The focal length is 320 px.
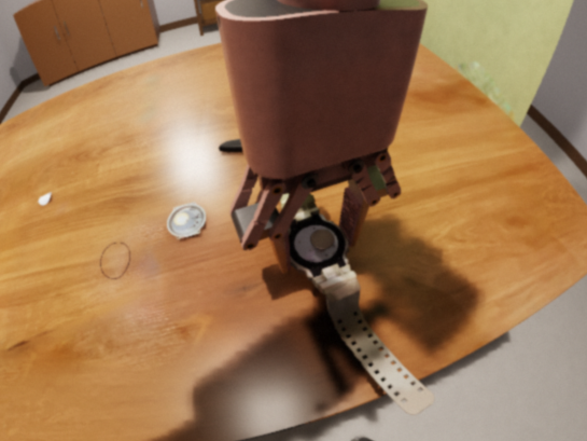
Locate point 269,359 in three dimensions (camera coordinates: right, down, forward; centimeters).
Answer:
(-2.0, 11.4, 24.5)

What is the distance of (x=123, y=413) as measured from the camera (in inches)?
8.38

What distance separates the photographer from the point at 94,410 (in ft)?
0.69

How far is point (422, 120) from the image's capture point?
0.43m

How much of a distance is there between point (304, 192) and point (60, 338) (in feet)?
0.94

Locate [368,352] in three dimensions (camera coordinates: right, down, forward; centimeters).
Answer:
(5.4, 9.4, 21.2)

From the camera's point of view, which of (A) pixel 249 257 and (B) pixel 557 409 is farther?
(B) pixel 557 409

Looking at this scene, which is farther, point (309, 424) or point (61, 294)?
point (309, 424)

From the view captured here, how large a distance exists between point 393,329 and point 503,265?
14.6cm

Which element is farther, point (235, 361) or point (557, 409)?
point (557, 409)

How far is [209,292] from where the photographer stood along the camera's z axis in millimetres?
282

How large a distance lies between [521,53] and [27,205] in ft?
2.61

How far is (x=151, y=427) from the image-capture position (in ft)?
0.68

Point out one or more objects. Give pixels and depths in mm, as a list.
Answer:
- white strap watch (312, 236): 261 mm

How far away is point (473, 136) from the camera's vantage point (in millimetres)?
407

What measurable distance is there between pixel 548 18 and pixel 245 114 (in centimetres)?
48.9

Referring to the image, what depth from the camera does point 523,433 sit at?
0.70 metres

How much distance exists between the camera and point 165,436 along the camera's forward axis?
8.04 inches
